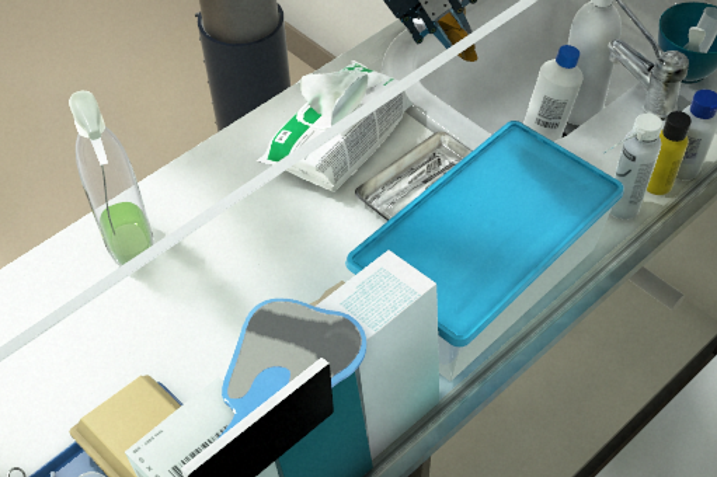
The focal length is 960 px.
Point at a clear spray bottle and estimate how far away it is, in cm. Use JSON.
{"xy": [108, 194], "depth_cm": 121.3}
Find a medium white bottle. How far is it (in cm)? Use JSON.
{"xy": [564, 91], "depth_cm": 152.9}
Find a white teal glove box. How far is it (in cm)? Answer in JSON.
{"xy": [383, 306], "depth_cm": 101.4}
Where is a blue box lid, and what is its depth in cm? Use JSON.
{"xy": [491, 218], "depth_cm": 121.7}
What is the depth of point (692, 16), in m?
1.51
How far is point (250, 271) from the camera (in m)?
1.33
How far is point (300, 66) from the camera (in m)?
2.93
